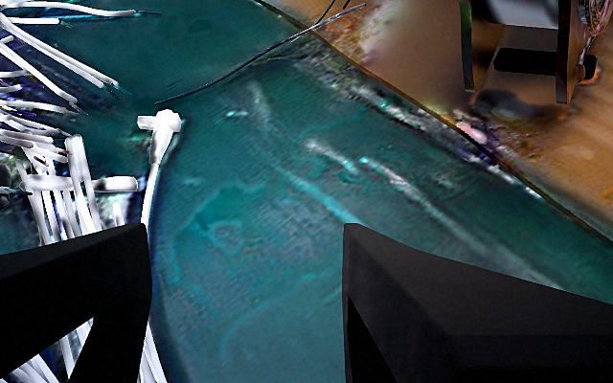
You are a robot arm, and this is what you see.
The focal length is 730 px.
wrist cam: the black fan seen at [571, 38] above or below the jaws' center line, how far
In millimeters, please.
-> up 5 mm
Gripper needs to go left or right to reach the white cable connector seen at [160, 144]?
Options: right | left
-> left
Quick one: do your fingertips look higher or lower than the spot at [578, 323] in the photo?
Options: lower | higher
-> higher
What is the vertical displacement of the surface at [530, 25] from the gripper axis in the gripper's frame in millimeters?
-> up 4 mm
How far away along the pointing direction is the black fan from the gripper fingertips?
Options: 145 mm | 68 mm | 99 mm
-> 145 mm
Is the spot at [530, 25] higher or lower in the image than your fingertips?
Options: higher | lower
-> higher
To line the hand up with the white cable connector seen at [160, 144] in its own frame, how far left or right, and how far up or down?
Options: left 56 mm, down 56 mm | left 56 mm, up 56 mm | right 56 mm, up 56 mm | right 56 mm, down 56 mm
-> left 56 mm, down 56 mm
